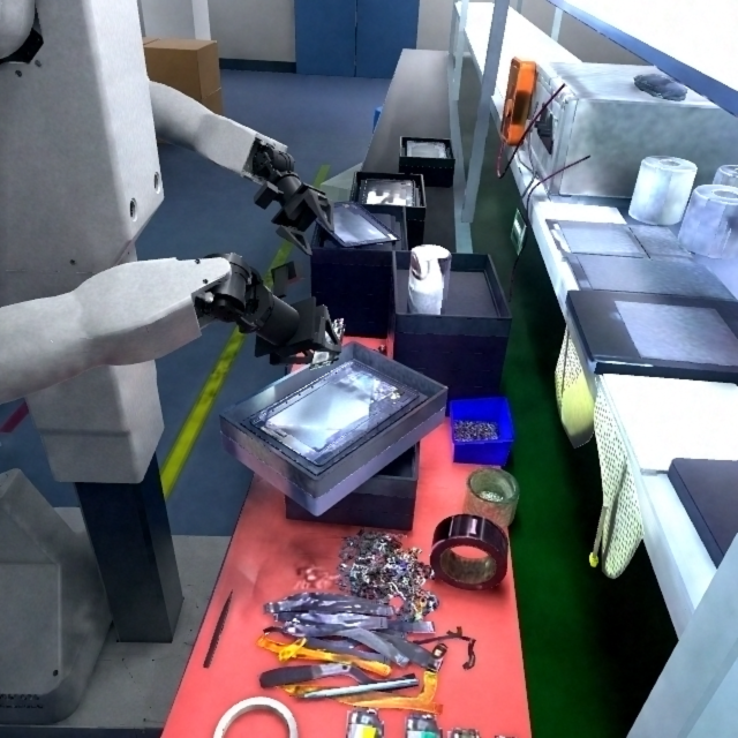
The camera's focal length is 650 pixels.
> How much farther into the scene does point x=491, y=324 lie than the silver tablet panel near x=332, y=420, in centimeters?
18.8 cm
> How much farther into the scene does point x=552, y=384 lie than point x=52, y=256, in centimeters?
56.5 cm
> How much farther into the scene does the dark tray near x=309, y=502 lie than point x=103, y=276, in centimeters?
17.1 cm
